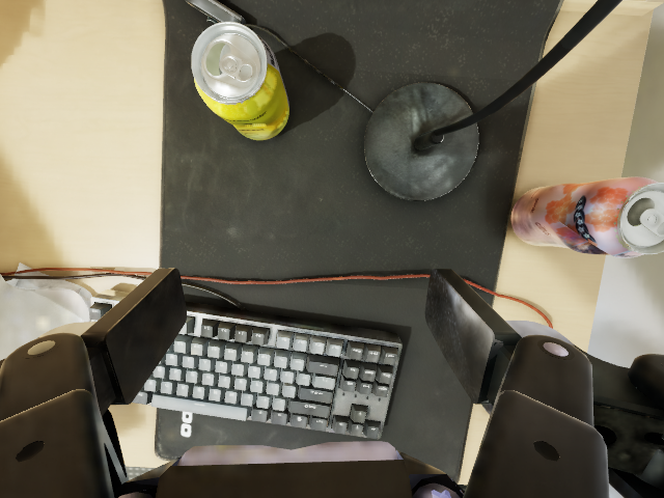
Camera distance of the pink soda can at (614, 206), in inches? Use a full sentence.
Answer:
From the viewpoint of this photo, the pink soda can at (614, 206) is 9.3 in away.
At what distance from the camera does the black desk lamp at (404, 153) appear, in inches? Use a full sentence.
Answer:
The range from the camera to the black desk lamp at (404, 153) is 12.3 in.
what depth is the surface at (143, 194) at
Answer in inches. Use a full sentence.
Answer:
The range from the camera to the surface at (143, 194) is 12.9 in.
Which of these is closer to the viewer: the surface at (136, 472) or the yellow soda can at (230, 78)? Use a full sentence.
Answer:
Measured from the camera, the closer of the surface at (136, 472) and the yellow soda can at (230, 78) is the yellow soda can at (230, 78).
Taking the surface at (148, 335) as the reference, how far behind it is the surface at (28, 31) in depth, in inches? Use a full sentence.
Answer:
Relative to the camera, the surface at (28, 31) is deeper than the surface at (148, 335) by 8.6 in.
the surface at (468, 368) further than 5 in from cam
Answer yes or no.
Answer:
no
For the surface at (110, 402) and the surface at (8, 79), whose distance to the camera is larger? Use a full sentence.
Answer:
Between the surface at (110, 402) and the surface at (8, 79), the more distant from the lens is the surface at (8, 79).
